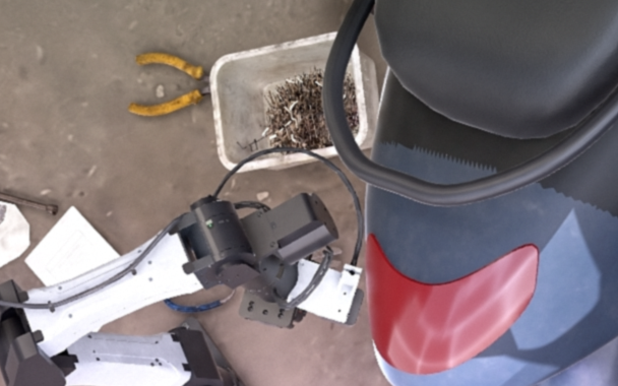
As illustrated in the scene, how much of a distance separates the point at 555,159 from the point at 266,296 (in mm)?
691

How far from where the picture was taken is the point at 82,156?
2.938 m

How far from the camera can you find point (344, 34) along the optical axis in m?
2.044

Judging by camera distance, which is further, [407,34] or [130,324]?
[130,324]

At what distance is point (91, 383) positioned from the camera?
8.310ft

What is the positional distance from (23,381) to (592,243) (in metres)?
0.711

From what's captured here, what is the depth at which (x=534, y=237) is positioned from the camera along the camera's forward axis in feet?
6.434

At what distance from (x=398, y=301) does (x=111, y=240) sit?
0.931 metres

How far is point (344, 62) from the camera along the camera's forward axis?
2.032 meters

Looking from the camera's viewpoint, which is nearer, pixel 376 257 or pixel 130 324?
pixel 376 257

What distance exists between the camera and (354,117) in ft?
9.009

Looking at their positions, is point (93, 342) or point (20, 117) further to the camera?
point (20, 117)

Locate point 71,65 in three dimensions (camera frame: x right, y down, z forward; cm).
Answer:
(-31.0, -16.6, 298.3)

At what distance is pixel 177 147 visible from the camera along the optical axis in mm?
2885

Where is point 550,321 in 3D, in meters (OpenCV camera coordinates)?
(0.211, 0.112, 1.995)

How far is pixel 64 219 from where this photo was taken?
9.586 ft

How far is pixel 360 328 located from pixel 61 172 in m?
0.482

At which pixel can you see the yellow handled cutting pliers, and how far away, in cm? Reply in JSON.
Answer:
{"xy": [196, 93], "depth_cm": 287.7}

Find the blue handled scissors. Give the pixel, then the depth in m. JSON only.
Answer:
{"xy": [205, 306], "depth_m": 2.797}
